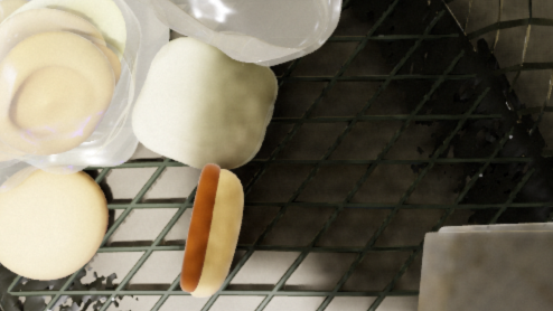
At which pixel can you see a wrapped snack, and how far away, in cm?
[84,48], 19.7 cm

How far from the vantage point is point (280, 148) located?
8.56 inches

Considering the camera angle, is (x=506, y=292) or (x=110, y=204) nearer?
(x=506, y=292)

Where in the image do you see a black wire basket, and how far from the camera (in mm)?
[428, 36], 217 mm

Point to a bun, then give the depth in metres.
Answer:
(26, 233), 0.214 metres

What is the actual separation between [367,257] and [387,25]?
0.048 m

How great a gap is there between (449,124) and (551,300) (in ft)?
0.547

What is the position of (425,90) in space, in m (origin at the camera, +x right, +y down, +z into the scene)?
(0.030, -0.013, 0.217)

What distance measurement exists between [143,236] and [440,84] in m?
0.069

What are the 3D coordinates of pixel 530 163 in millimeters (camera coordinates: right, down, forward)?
(51, 2, 213)

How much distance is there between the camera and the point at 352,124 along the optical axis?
0.217 m

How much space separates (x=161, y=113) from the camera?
21.0 cm

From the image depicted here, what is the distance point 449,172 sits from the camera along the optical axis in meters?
0.218

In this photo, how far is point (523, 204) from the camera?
212mm

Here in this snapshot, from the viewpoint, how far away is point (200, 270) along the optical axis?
0.196 m

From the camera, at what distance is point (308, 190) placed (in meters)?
0.220

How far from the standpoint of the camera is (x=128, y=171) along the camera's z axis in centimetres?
22.4

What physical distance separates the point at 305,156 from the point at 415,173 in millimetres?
23
